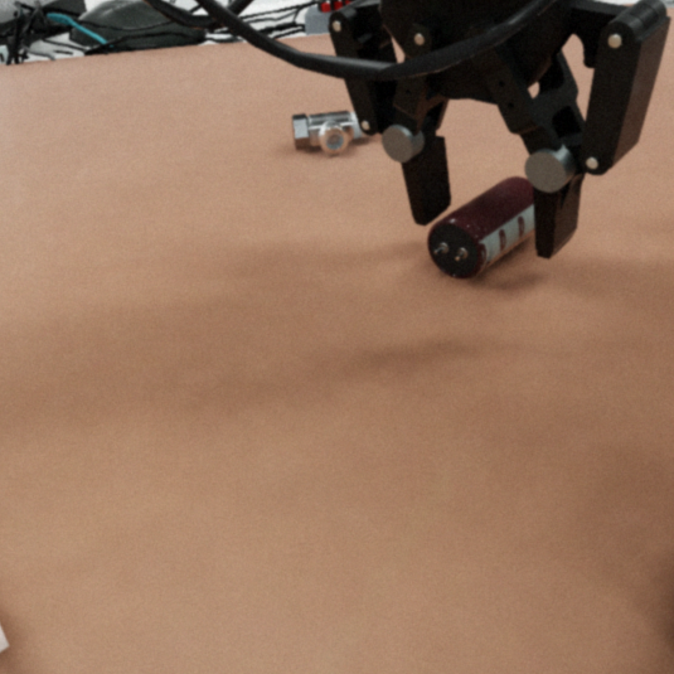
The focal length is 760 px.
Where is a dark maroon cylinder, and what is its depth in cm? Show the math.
Pixel: (457, 250)
Opposite edges: (468, 201), (502, 254)
Apparent size = √((502 − 468)² + (254 − 201)²) = 63 px
Actual size ≈ 2.9 cm
Distance = focal length × actual size ÷ apparent size = 760 × 2.9 ÷ 63 = 35.0 cm
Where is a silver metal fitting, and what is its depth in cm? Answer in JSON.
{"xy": [345, 125], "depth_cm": 52.7}
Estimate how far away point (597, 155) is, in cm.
28.2
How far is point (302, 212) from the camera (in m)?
0.442
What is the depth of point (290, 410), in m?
0.282
